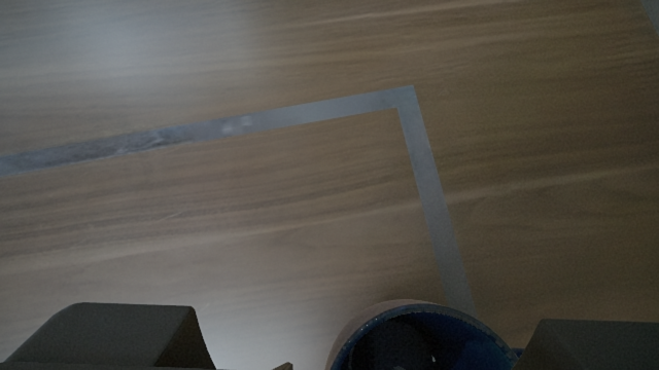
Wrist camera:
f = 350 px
- Checking alignment with point column 361, row 229: does the arm go left or right?
A: right
B: left
- A
- How should I move — left/right, up/down — so the gripper aims at point column 477, row 189?
A: right by 10.2 centimeters, up by 2.8 centimeters
B: right by 10.2 centimeters, down by 2.8 centimeters
C: left by 10.2 centimeters, down by 2.8 centimeters
D: left by 10.2 centimeters, up by 2.8 centimeters
- A
- Point column 361, row 229: how far above or below the gripper axis, as the wrist camera sees it?
- Up by 0.3 centimeters
- How much more forward travel do the fingers need to be level with point column 361, row 229?
A: 6.2 centimeters
B: 12.0 centimeters
- B
